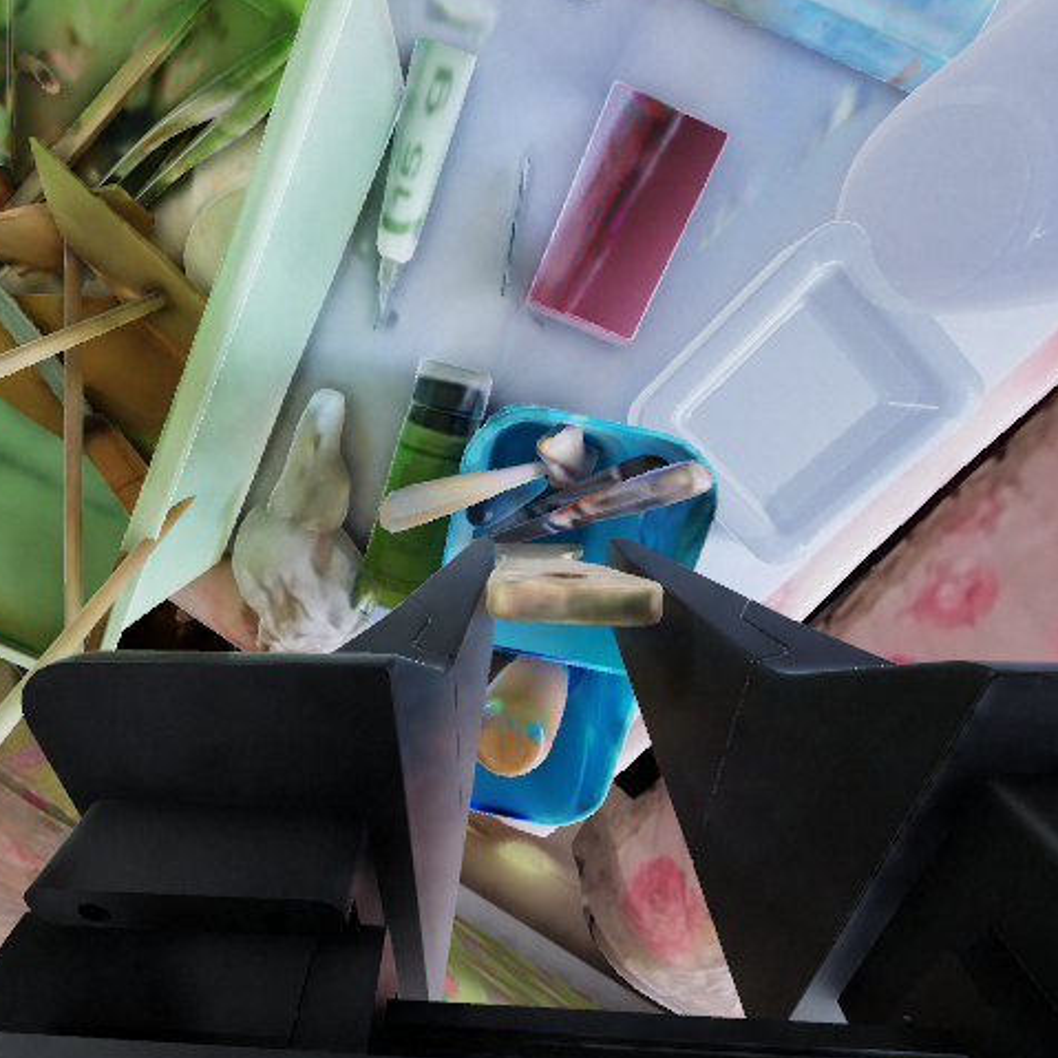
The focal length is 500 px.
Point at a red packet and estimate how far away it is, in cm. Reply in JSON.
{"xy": [646, 202], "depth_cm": 22.5}
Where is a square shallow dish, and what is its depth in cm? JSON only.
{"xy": [875, 394], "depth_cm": 25.7}
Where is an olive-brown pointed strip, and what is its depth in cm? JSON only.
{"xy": [113, 237], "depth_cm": 23.3}
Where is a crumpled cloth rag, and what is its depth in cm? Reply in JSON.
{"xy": [314, 562], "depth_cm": 27.5}
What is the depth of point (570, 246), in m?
0.23
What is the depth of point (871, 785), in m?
0.04
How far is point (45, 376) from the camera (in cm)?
27.0
